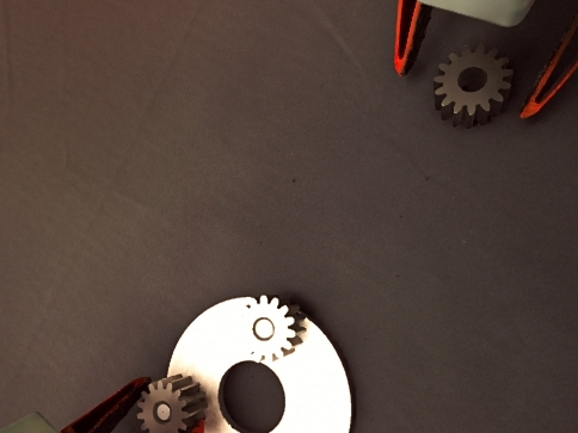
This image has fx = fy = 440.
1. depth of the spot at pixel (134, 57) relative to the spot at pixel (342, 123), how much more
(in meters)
about 0.068 metres
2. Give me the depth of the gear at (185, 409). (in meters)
about 0.285 metres
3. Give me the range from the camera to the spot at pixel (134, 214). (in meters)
about 0.358 metres
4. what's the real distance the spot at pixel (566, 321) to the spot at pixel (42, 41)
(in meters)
about 0.484 metres
